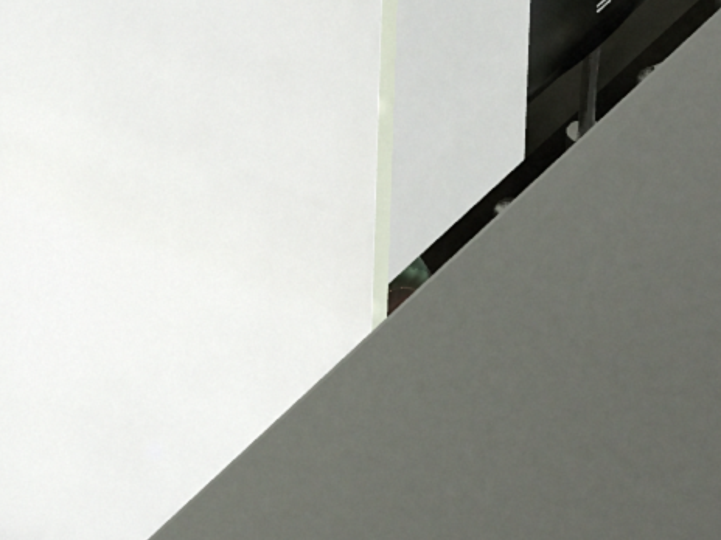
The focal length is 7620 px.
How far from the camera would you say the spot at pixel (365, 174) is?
Around 4.12 metres.
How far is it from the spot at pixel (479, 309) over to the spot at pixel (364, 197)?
Around 1.52 metres.
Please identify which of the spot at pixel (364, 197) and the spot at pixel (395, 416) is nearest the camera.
The spot at pixel (395, 416).
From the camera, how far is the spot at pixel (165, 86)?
Around 4.16 metres.
